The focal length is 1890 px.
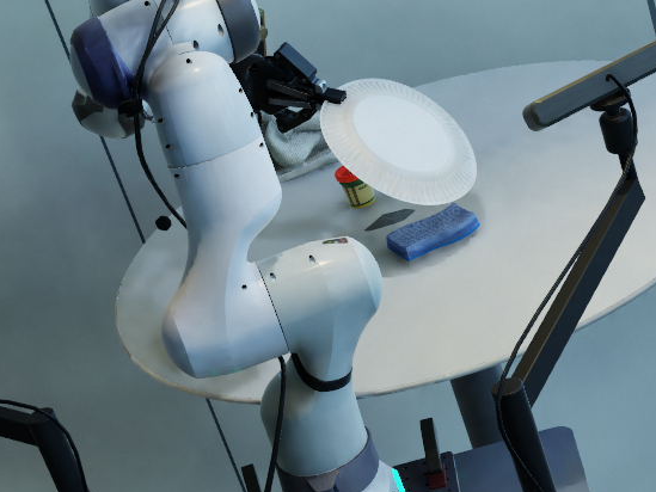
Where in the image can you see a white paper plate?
(392, 131)

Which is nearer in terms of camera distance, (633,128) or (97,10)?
(633,128)

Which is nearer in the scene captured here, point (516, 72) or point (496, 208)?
point (496, 208)

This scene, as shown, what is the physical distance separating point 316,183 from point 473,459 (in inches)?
22.81

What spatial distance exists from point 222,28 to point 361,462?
0.52m

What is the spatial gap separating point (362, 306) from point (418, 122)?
48.0 cm

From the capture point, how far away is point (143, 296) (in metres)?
2.68

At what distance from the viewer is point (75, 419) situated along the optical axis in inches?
143.80

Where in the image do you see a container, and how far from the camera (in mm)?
[353, 192], 2699 mm

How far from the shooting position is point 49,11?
326.1cm

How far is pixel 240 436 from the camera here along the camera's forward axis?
11.985ft

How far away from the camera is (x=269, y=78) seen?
2.51 metres

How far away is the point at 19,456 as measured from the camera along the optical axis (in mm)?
3700

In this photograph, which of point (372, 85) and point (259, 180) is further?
point (372, 85)

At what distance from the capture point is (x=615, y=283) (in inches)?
90.52

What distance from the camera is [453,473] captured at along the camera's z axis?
2.40m

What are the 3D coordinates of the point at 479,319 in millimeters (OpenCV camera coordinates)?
(186, 90, 2325)

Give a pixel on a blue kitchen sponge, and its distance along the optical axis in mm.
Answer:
(445, 225), 2538 mm

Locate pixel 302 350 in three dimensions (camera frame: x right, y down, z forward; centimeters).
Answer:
(-2.8, 11.7, 210.6)

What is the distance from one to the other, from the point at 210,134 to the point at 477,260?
0.56 meters
